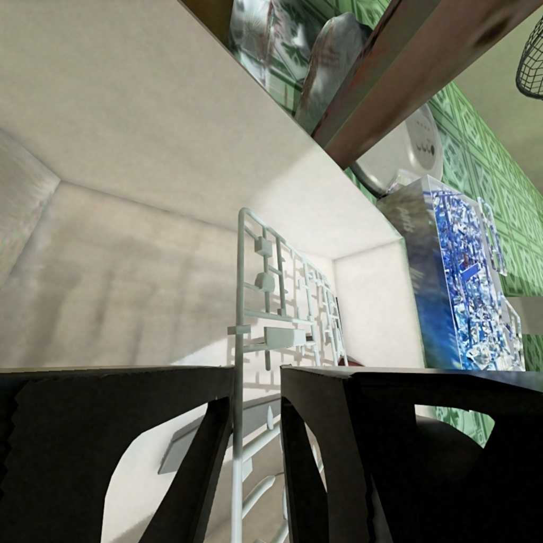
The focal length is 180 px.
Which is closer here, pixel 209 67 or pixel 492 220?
pixel 209 67

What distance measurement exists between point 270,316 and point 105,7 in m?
0.101

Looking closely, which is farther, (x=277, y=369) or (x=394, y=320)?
(x=394, y=320)

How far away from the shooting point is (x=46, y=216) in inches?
2.88

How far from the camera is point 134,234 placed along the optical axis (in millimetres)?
93

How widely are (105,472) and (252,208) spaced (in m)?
0.114

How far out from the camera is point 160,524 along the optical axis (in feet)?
0.122

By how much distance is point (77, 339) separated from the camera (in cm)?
7.5

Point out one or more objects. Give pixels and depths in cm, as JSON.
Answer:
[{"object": "white parts runner", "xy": [239, 458], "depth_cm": 5.6}]

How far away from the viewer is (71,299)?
0.248ft

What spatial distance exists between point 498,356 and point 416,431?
16.43 inches

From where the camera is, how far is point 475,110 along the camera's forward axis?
2.821 ft

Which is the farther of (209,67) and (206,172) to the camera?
(206,172)

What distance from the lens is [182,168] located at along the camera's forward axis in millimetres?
80

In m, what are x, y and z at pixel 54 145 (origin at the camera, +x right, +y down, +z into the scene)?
(-0.077, -0.045, 0.064)

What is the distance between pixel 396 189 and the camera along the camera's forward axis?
0.314m

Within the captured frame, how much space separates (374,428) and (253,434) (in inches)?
6.03

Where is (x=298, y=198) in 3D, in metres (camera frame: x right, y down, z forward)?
(0.017, -0.045, 0.110)
